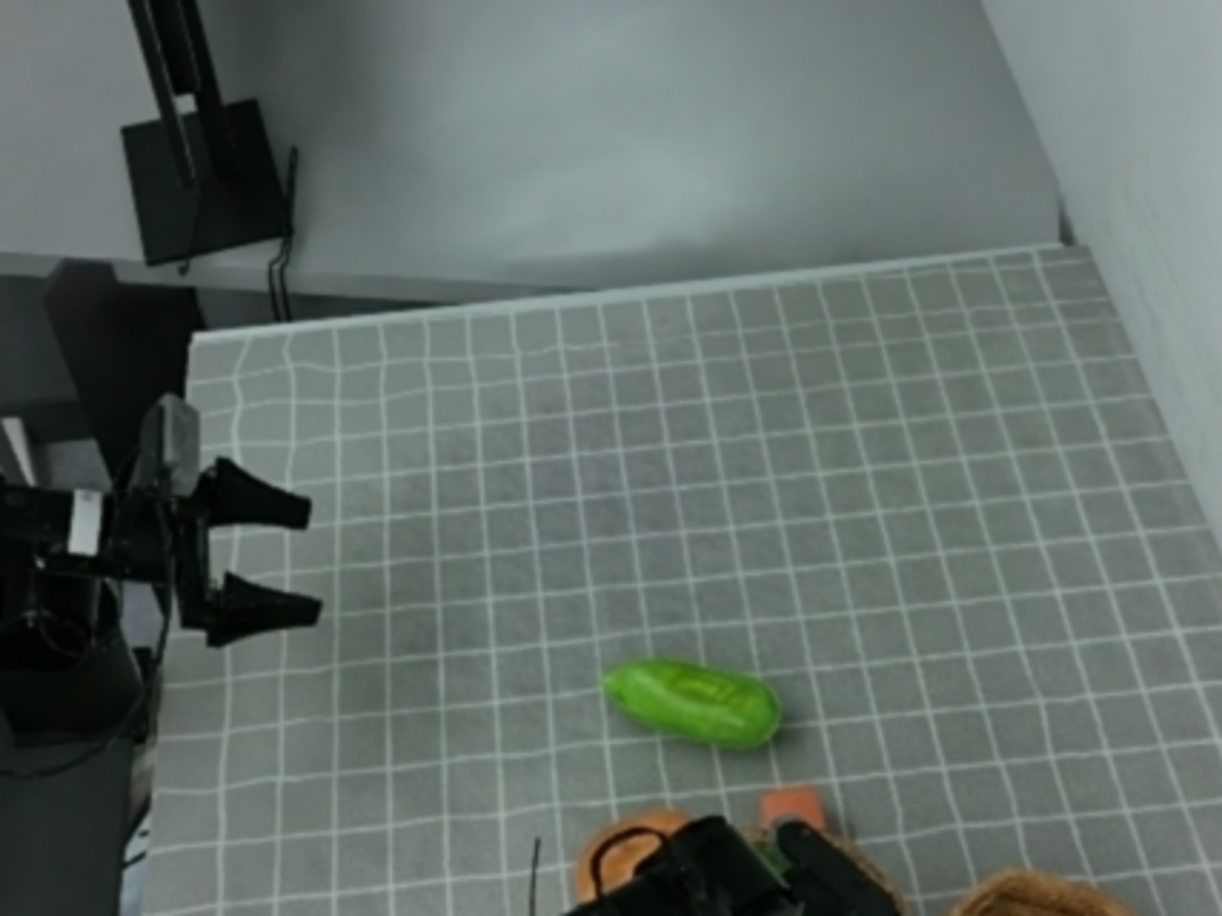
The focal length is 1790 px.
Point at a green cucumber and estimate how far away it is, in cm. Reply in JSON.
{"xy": [711, 717], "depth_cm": 124.2}
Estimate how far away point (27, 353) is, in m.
2.45
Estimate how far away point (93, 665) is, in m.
1.25
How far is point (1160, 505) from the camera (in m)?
1.40
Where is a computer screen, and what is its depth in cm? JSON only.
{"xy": [167, 35], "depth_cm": 155.9}
